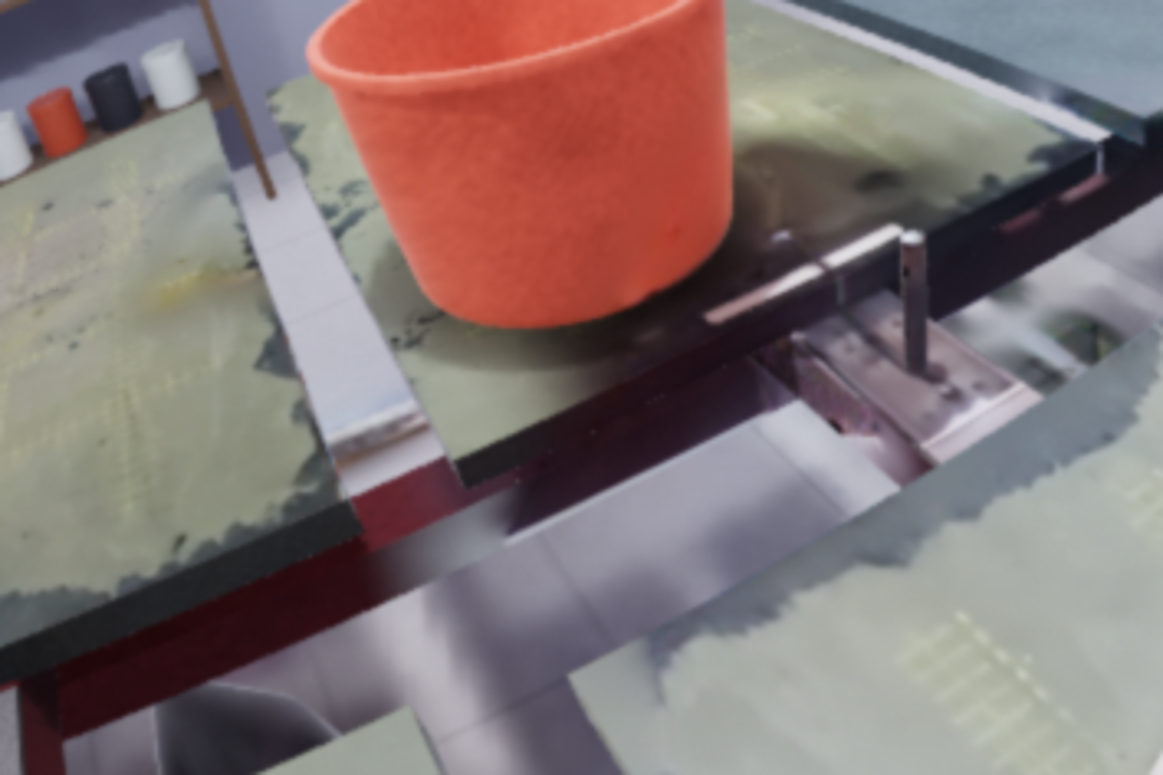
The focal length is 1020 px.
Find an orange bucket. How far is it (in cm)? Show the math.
Location: (556, 185)
Edges: (368, 175), (729, 85)
Size in pixels = sqrt((729 - 368)^2 + (175 - 85)^2) = 372 px
True size ≈ 18.3 cm
Distance from the camera = focal length * true size / size in pixels = 1020 * 18.3 / 372 = 50.2 cm
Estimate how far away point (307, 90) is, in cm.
88.2
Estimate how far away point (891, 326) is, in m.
0.498
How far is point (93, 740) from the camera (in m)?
1.311
